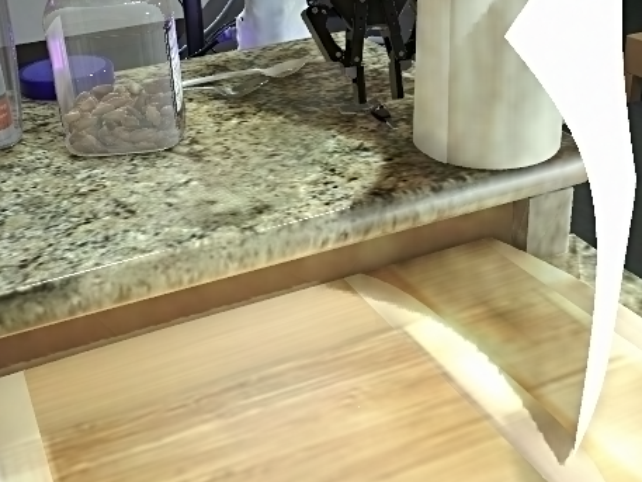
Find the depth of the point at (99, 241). 673 millimetres
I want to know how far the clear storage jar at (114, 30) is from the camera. 760 millimetres
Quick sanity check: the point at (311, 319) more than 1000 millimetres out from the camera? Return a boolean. false
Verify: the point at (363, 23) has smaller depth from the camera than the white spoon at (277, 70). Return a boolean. true
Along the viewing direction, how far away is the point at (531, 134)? 744 millimetres
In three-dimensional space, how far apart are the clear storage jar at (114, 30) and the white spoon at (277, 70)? 296 millimetres
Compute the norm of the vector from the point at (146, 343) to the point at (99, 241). 93 millimetres
